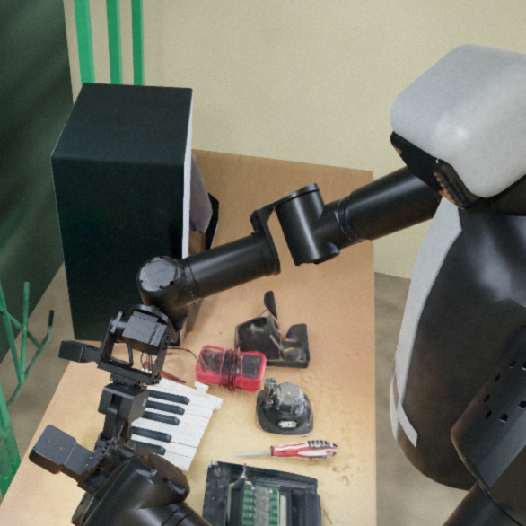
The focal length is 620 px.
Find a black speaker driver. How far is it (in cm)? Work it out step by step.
Location: (286, 404)
Opposite edges: (256, 403), (314, 411)
Apparent size = √((314 − 256)² + (411 − 403)²) = 59 px
True size ≈ 11.1 cm
Distance from the camera = focal length × true size ÷ apparent size = 620 × 11.1 ÷ 59 = 116.6 cm
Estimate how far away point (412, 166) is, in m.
0.610
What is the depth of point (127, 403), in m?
0.986
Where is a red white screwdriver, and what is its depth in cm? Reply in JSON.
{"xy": [305, 451], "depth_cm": 110.8}
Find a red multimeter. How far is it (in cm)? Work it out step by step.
Location: (258, 361)
Opposite edges: (228, 368), (262, 375)
Apparent size = √((262 − 228)² + (375 − 368)²) = 35 px
True size ≈ 6.9 cm
Distance from the camera = focal length × true size ÷ apparent size = 620 × 6.9 ÷ 35 = 122.2 cm
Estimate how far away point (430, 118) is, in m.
0.530
